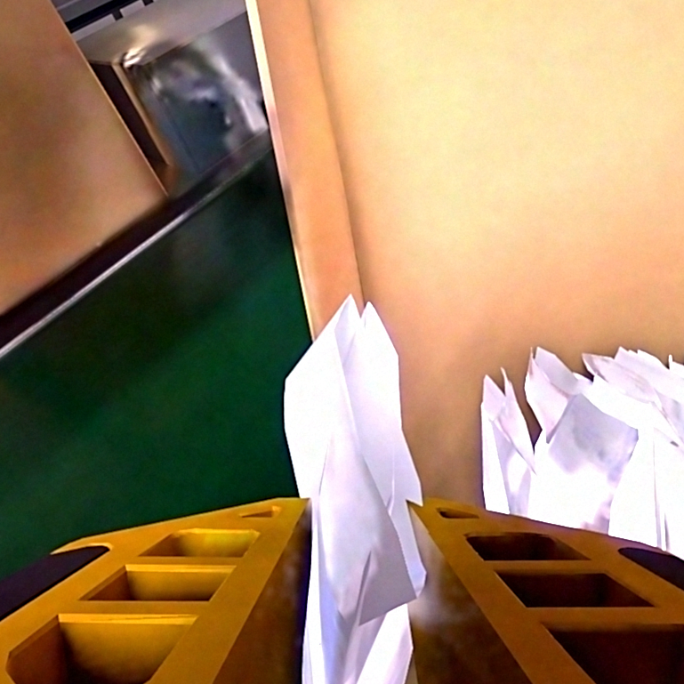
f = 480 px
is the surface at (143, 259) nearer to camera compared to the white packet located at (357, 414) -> No.
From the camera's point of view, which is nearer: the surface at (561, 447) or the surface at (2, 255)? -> surface at (561, 447)
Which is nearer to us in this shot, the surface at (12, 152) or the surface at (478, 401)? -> surface at (478, 401)
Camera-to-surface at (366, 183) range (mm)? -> 261
